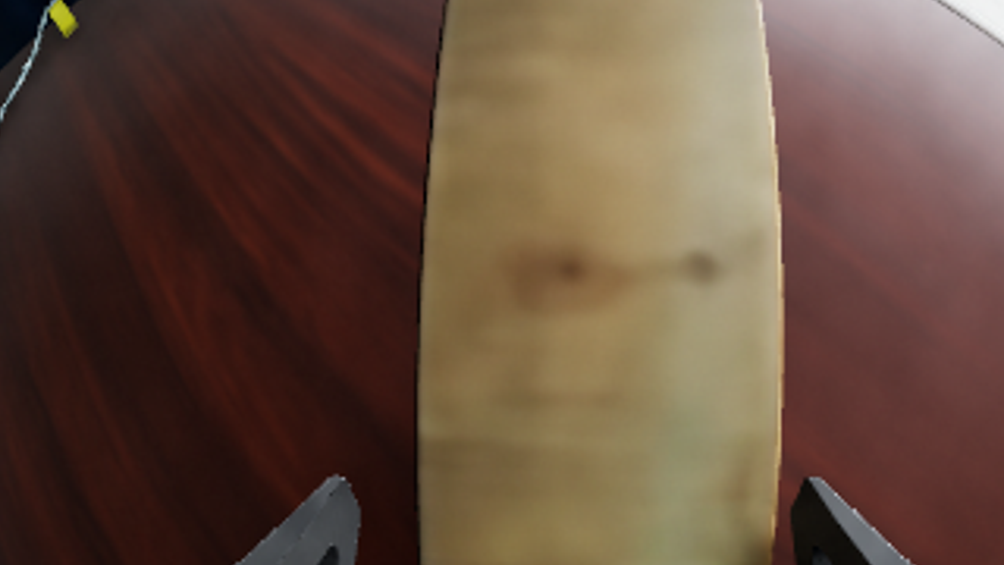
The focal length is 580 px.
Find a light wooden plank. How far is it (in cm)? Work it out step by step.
Position in the image: (632, 309)
Opposite edges: (424, 175), (777, 175)
Size in the image = 777 − 424 = 353 px
True size ≈ 7.8 cm
Depth = focal length × true size ÷ size in the image = 580 × 7.8 ÷ 353 = 12.8 cm
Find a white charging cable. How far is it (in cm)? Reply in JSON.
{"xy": [64, 17], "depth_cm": 27.0}
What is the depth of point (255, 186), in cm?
20.5
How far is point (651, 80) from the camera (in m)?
0.125
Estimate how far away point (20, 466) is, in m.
0.147
